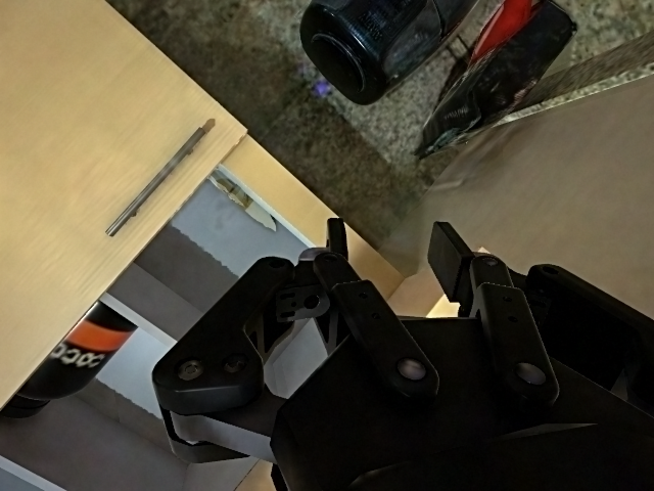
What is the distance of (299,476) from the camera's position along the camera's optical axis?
6.2 centimetres

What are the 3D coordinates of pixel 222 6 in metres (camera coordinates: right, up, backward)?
(-0.242, 0.551, -0.808)

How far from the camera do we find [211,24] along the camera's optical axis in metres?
0.806

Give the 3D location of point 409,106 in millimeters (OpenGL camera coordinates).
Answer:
(219, 369, -931)

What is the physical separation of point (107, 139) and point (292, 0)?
1.931 feet

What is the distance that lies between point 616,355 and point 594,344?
0.011 meters

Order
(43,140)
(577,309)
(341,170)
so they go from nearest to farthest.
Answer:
(577,309) < (43,140) < (341,170)

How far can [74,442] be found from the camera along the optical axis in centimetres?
71.9

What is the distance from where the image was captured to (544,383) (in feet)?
0.237

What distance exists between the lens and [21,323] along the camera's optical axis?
0.519m

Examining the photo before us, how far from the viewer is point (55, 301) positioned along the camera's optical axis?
1.728 ft

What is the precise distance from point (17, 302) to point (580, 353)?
67.4 cm

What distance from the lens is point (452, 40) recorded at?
0.920 meters

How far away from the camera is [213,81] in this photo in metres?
0.819

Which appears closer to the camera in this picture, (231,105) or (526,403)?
(526,403)

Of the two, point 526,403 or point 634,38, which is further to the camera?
point 634,38

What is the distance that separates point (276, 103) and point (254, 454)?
2.881ft

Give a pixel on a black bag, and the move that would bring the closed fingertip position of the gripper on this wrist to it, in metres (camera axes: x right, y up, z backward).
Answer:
[507, 90], offset (0.330, 0.303, -0.522)
